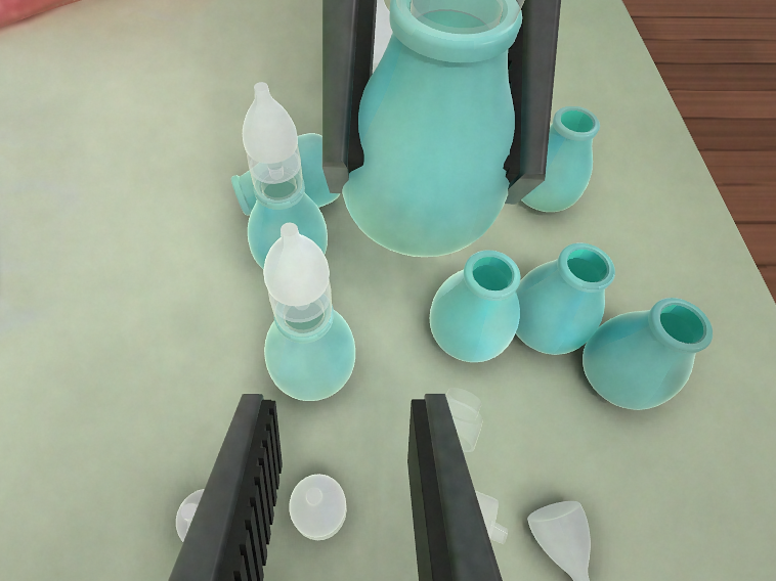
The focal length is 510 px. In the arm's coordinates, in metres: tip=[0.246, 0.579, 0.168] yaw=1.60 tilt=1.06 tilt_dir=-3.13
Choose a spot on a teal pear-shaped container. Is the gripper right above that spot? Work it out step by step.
Teal pear-shaped container: at (551, 319)
Where the gripper would land: (346, 495)
Gap right in the picture ≈ 0.081 m
Gap up in the picture ≈ 0.060 m
Picture right, in the arm's axes = (cos(yaw), sin(yaw)) = (cos(1.60), sin(1.60)) = (-0.029, 1.000)
Picture up, in the arm's axes = (-sin(yaw), cos(yaw)) = (-1.000, -0.029)
Move = gap right · picture right + gap up · picture up = 0.081 · (-0.029, 1.000) + 0.060 · (-1.000, -0.029) = (-0.062, 0.079) m
Target = tip + move = (0.246, 0.579) + (-0.062, 0.079) = (0.184, 0.658) m
Distance to move = √((-0.062)² + 0.079²) = 0.100 m
Lined up (within 0.02 m)? 0.100 ≥ 0.02, so no
